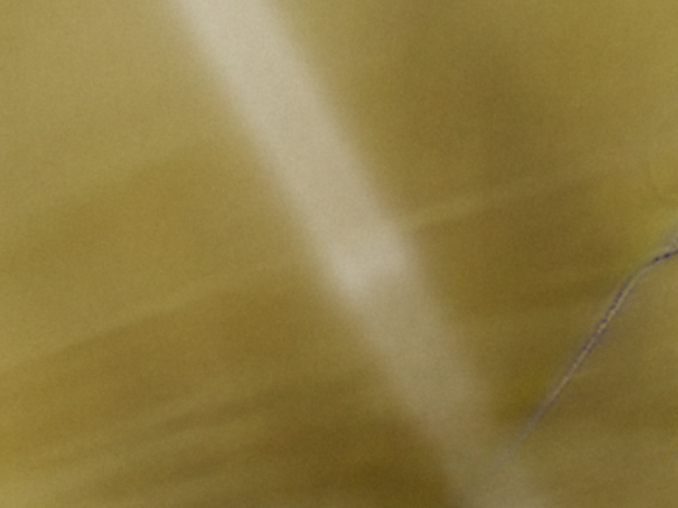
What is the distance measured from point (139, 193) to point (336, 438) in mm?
51

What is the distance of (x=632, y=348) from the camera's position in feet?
0.564

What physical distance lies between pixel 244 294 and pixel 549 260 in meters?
0.048

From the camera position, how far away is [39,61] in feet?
0.557

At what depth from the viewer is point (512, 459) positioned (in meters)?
0.175

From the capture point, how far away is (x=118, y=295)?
6.87 inches

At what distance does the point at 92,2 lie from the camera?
6.63 inches

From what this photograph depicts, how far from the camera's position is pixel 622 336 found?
0.172 meters

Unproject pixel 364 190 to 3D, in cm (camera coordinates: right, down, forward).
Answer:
(0.4, -1.0, 17.0)

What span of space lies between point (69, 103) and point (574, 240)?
82 millimetres

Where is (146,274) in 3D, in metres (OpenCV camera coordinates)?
(-0.031, 0.003, 0.174)

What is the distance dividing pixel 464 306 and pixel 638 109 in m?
0.040

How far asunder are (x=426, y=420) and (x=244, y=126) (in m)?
0.055

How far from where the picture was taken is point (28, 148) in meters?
0.172

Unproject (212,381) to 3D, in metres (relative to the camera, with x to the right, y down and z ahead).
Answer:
(-0.021, 0.021, 0.176)

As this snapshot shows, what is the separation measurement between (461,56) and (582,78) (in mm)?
18

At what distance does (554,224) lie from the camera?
17.0 centimetres

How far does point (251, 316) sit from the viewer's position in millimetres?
174
